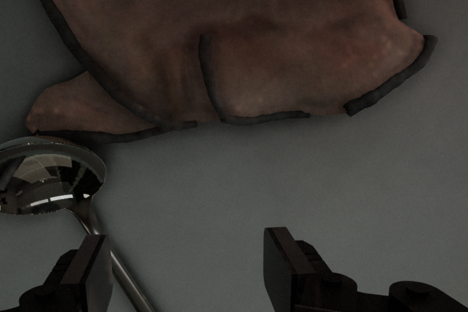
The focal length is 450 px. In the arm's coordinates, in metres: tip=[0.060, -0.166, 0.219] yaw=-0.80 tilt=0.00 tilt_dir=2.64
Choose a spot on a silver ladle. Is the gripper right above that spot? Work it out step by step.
Silver ladle: at (50, 184)
Spot straight below the gripper: (184, 169)
Gap right in the image ≈ -0.081 m
Gap up in the image ≈ -0.005 m
Image right, in the arm's axes = (cos(yaw), sin(yaw)) = (cos(-0.80), sin(-0.80)) = (0.697, -0.717)
Image up, in the arm's axes = (-sin(yaw), cos(yaw)) = (0.717, 0.697)
Move = gap right × image right + gap up × image up = -0.081 × (0.697, -0.717) + (-0.005) × (0.717, 0.697) = (-0.060, 0.055) m
Target = tip + move = (0.060, -0.166) + (-0.060, 0.055) = (0.000, -0.111) m
Distance to move = √((-0.060)² + 0.055²) = 0.081 m
Lined up (within 0.02 m)? 0.081 ≥ 0.02, so no
